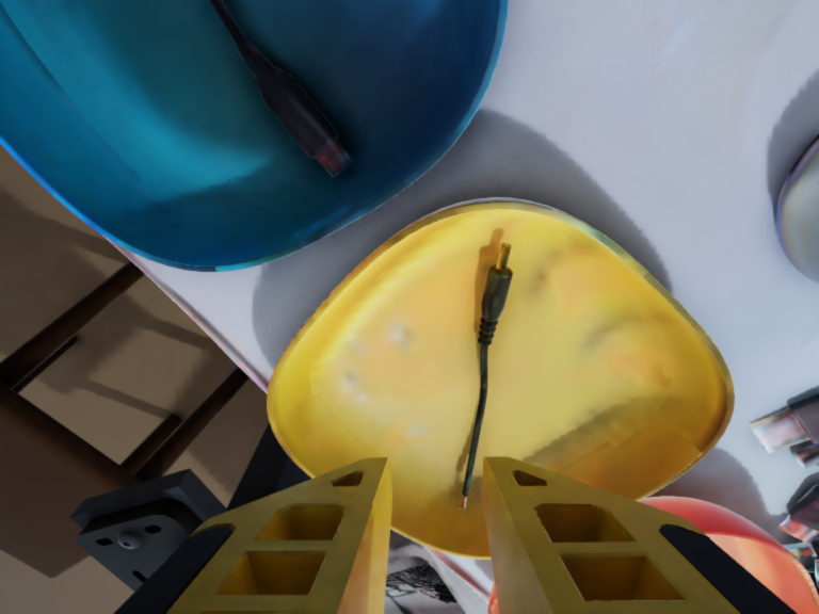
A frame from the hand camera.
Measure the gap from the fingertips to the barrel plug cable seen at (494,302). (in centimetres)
7.5
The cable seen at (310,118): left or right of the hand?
left
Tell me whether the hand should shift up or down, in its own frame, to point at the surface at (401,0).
up
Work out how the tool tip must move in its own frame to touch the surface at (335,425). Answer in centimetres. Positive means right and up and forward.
-3.9, -5.4, 7.9
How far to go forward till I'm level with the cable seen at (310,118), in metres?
0.071
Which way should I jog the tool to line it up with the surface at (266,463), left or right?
left
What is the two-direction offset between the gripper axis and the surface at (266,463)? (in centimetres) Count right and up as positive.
-12.9, -19.9
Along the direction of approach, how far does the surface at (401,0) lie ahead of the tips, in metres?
0.078
